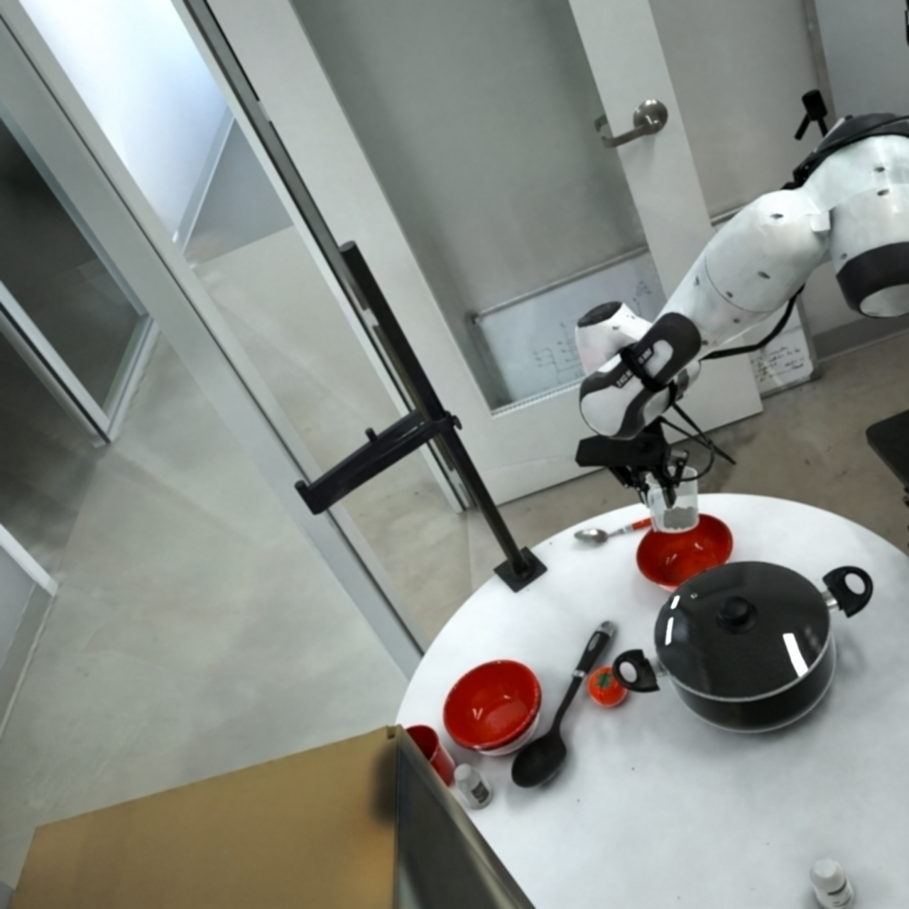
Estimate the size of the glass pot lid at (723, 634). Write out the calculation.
Physical size ≈ 24.6 cm
Edge pixels: (654, 648), (830, 613)
Apparent size = √((830 − 654)² + (648 − 613)²) = 179 px
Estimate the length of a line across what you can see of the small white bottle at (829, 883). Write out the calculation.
Physical size ≈ 4.0 cm
Edge pixels: (814, 888), (847, 879)
Apparent size = √((847 − 814)² + (888 − 879)²) = 34 px
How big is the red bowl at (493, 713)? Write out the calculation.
Physical size ≈ 16.3 cm
Edge pixels: (444, 727), (537, 680)
Apparent size = √((537 − 444)² + (727 − 680)²) = 104 px
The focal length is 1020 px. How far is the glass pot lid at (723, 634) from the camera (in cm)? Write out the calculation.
Depth = focal length × physical size ÷ apparent size = 1020 × 24.6 ÷ 179 = 140.2 cm
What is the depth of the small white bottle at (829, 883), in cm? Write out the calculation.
Depth = focal length × physical size ÷ apparent size = 1020 × 4.0 ÷ 34 = 120.0 cm
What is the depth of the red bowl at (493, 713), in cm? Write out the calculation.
Depth = focal length × physical size ÷ apparent size = 1020 × 16.3 ÷ 104 = 159.9 cm
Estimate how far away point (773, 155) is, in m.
2.724
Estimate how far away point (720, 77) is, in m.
2.592
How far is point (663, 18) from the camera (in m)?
2.499
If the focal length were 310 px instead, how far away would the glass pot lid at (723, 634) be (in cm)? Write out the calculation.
Depth = focal length × physical size ÷ apparent size = 310 × 24.6 ÷ 179 = 42.6 cm
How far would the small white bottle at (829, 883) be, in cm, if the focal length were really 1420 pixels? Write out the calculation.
Depth = focal length × physical size ÷ apparent size = 1420 × 4.0 ÷ 34 = 167.1 cm
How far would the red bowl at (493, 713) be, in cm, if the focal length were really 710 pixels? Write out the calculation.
Depth = focal length × physical size ÷ apparent size = 710 × 16.3 ÷ 104 = 111.3 cm
